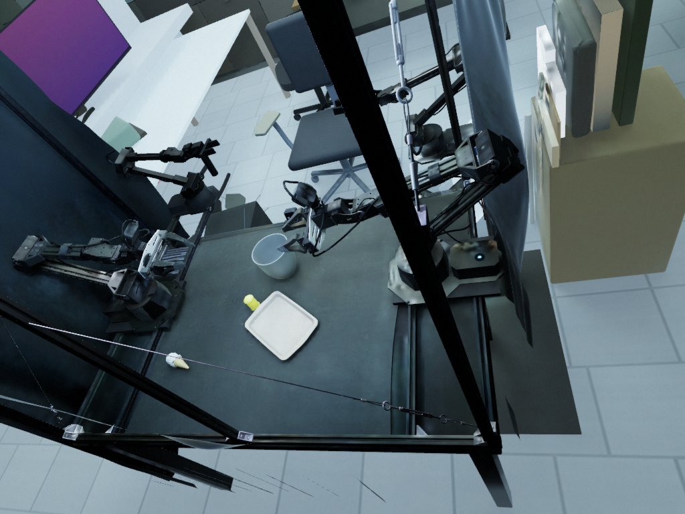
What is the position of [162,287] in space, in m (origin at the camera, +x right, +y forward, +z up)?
(-0.609, 1.433, -0.103)

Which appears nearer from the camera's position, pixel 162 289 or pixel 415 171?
pixel 415 171

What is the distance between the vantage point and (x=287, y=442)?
100.1cm

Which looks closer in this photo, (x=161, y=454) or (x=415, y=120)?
(x=415, y=120)

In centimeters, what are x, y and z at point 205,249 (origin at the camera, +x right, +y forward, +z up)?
(-52.2, 161.1, 2.9)

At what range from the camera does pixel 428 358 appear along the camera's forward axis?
102.2cm

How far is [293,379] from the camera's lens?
112.2cm

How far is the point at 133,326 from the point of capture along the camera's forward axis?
1.44 m

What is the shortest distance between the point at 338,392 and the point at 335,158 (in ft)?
4.93

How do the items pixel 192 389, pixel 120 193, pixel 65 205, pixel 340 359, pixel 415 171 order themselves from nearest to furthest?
pixel 415 171 < pixel 340 359 < pixel 192 389 < pixel 65 205 < pixel 120 193

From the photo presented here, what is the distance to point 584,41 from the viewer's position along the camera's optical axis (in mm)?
1153

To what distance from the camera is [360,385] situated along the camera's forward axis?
1042mm

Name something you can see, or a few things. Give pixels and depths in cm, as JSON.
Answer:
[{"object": "thin rectangular slab", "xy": [556, 128], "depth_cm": 128.3}, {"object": "grey round container", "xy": [285, 267], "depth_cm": 129.9}, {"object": "shallow rectangular tray", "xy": [288, 330], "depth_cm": 122.3}]

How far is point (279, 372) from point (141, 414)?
0.45 metres

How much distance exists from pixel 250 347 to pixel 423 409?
0.54 m

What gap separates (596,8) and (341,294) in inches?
40.81

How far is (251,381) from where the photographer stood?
116.6 centimetres

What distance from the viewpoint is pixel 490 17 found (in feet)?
2.33
